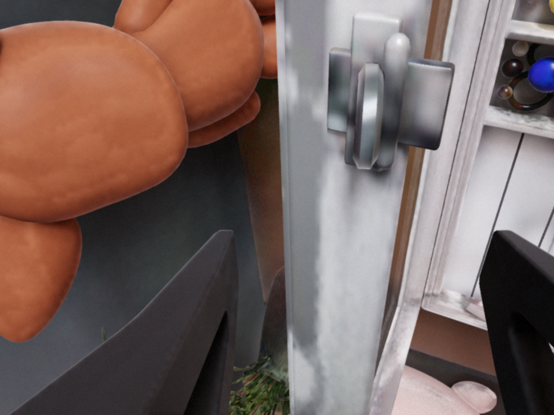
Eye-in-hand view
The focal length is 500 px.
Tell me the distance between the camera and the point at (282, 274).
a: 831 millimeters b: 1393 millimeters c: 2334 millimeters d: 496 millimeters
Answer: d: 496 millimeters
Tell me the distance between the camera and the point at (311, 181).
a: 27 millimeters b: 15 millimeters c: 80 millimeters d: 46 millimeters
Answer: c: 80 millimeters
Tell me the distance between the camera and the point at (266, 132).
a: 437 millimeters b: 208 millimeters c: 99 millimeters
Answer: a: 437 millimeters
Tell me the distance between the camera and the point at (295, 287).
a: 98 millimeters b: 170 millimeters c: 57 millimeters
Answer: a: 98 millimeters
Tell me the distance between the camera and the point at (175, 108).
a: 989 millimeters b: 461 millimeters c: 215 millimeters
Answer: c: 215 millimeters
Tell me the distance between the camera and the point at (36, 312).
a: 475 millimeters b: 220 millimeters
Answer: b: 220 millimeters
